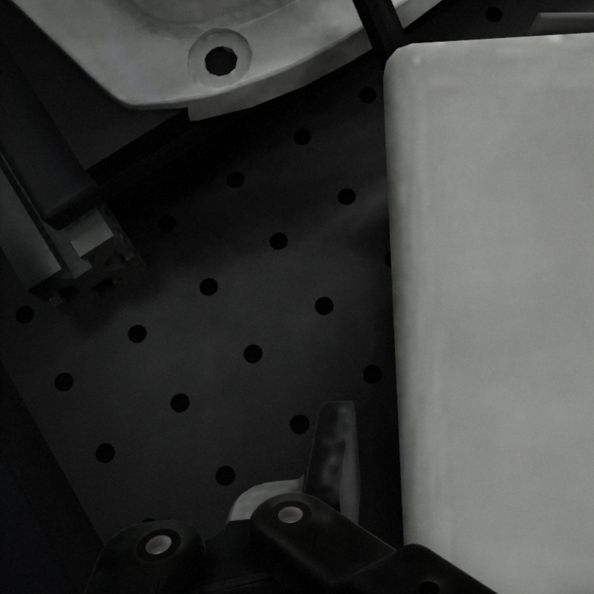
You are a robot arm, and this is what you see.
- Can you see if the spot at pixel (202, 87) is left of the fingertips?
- Yes.
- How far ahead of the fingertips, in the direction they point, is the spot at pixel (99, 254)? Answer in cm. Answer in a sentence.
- The axial distance from the jaws to the spot at pixel (99, 254) is 5.1 centimeters.
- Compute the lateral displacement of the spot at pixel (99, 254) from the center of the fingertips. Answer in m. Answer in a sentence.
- The horizontal offset in the image from the tool tip to the spot at pixel (99, 254) is 0.117 meters left.
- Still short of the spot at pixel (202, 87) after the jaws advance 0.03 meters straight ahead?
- Yes.
